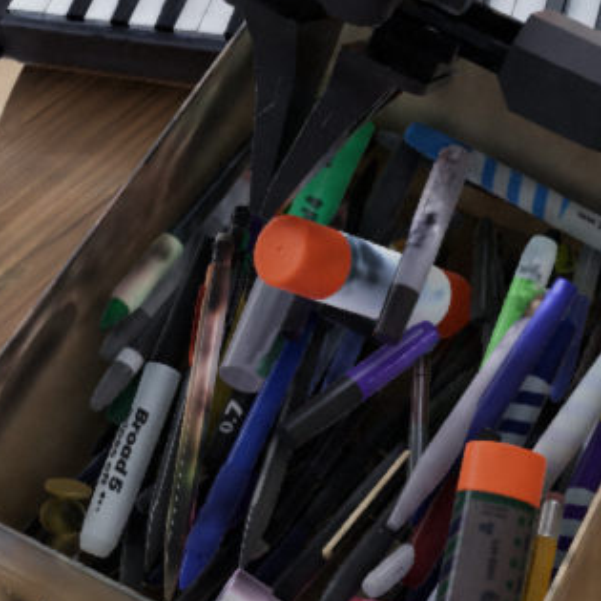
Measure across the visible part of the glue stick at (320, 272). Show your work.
True size ≈ 2.6 cm
Endpoints: (312, 299), (335, 229)
Size in the image = √((335 - 312)² + (299 - 229)²) = 74 px
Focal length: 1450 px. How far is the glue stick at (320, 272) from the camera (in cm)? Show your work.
Depth = focal length · true size / size in the image = 1450 · 2.6 / 74 = 50.9 cm
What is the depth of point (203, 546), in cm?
49.4
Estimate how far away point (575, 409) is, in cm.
47.7
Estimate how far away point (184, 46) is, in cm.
64.0
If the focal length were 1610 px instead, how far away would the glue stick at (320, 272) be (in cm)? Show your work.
Depth = focal length · true size / size in the image = 1610 · 2.6 / 74 = 56.6 cm
